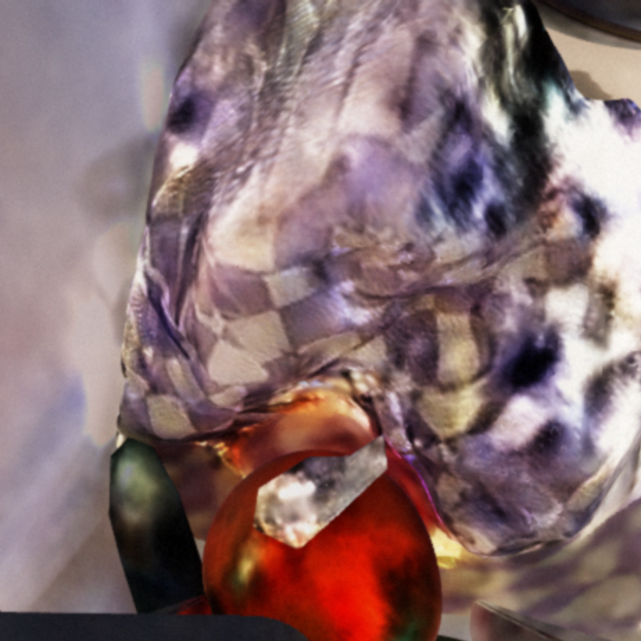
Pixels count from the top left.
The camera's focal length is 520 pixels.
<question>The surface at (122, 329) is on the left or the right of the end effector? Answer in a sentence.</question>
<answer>From the hand's current position, the surface at (122, 329) is to the left.</answer>
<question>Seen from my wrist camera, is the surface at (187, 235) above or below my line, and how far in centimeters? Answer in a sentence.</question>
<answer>Seen from the wrist camera, the surface at (187, 235) sits off the gripper axis vertically, at 10.2 cm up.</answer>
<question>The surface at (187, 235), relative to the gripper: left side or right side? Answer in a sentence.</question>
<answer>Horizontally, the surface at (187, 235) is offset from the gripper to the left.</answer>
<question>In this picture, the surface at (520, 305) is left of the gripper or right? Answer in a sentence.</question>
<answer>With the gripper as reference, the surface at (520, 305) sits to the right.</answer>
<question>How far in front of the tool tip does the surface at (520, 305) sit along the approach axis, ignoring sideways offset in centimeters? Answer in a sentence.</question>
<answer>To be level with the surface at (520, 305), the gripper must still advance 2.4 cm.</answer>
